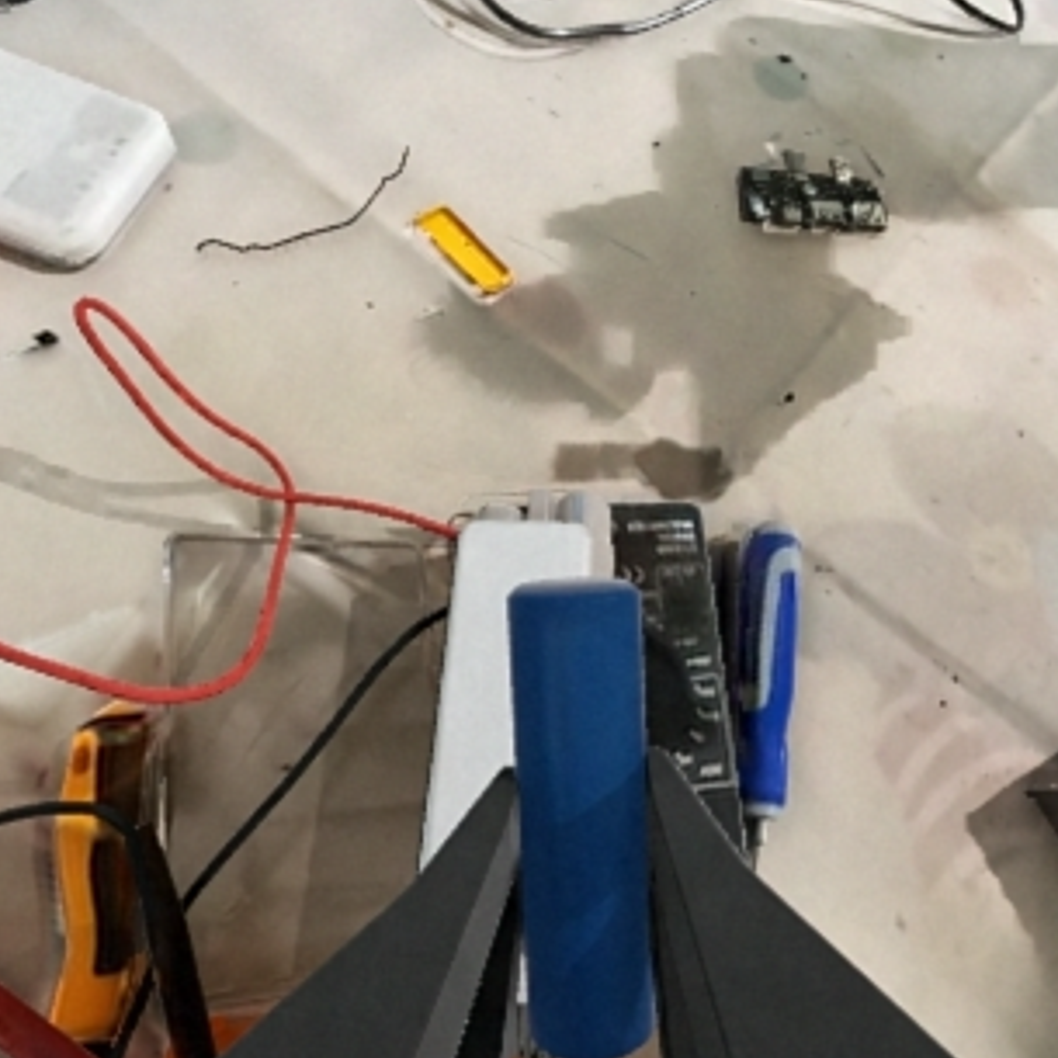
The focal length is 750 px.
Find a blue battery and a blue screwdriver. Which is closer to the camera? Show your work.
Blue battery: pixel (556, 702), depth ≈ 9.7 cm
Blue screwdriver: pixel (761, 792), depth ≈ 21.6 cm
Compare the depths: 9.7 < 21.6
Answer: blue battery
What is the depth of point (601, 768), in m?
0.097
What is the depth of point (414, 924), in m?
0.069
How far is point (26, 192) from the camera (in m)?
0.246
